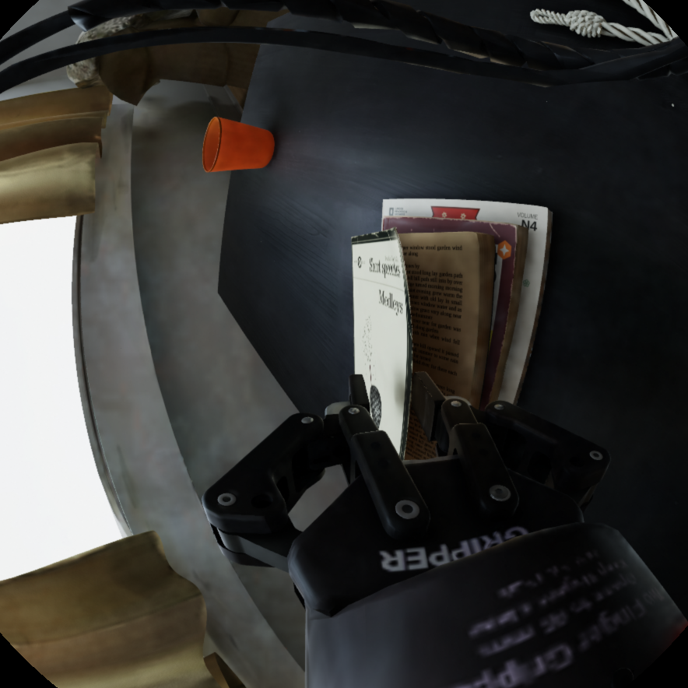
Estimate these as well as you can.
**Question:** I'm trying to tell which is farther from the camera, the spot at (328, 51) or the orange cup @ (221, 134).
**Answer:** The orange cup @ (221, 134)

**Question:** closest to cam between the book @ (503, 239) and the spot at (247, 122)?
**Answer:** The book @ (503, 239)

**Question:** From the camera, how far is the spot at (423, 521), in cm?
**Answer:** 6.3cm

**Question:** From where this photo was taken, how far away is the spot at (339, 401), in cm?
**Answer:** 35.4cm

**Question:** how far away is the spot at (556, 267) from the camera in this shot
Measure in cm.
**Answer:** 15.4cm

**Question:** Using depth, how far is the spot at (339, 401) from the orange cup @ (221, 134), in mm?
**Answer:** 350mm

